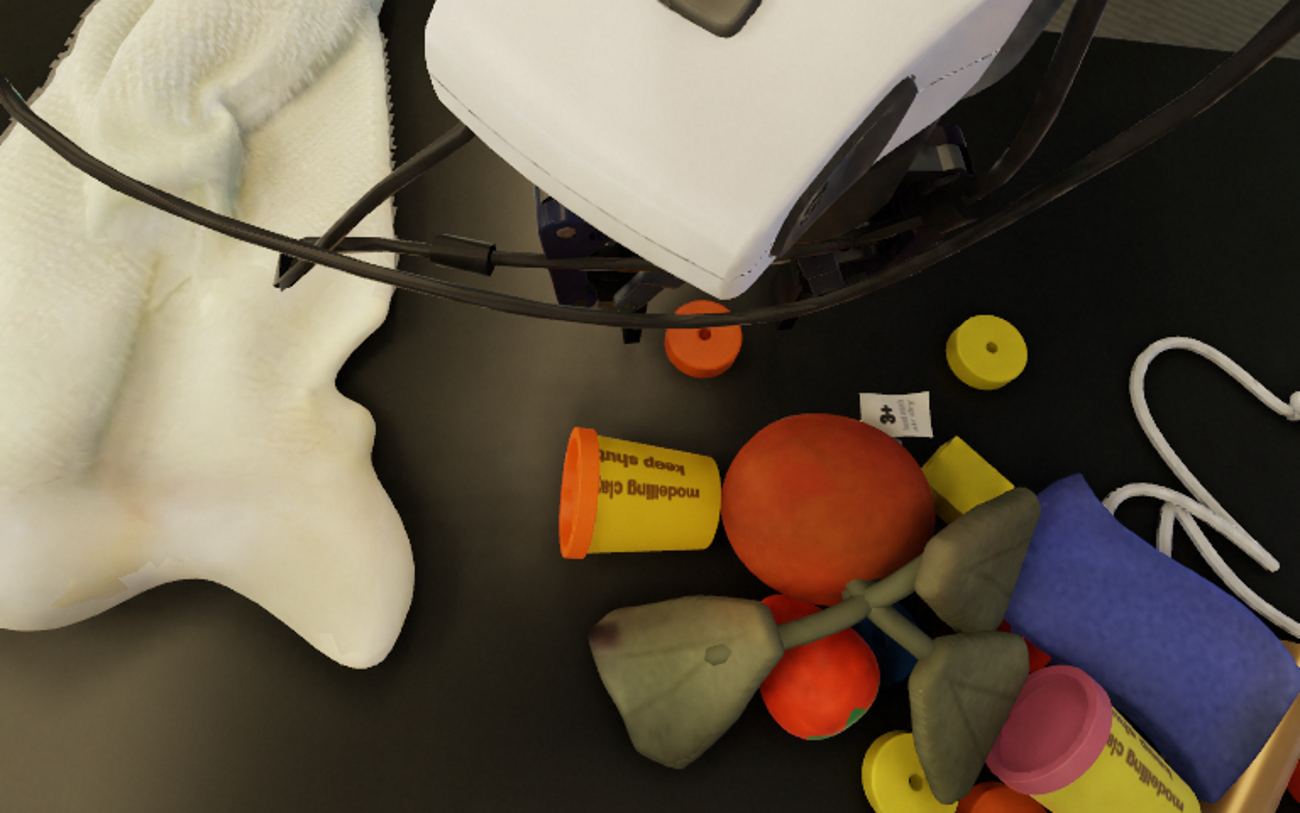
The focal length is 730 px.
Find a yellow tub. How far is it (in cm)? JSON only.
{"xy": [677, 519], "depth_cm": 26.9}
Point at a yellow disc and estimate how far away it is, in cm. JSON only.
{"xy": [997, 342], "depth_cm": 33.5}
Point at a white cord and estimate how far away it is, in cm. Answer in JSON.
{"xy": [1180, 507], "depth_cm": 32.1}
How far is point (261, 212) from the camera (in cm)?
32.0
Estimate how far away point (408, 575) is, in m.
0.272
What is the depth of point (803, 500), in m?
0.245
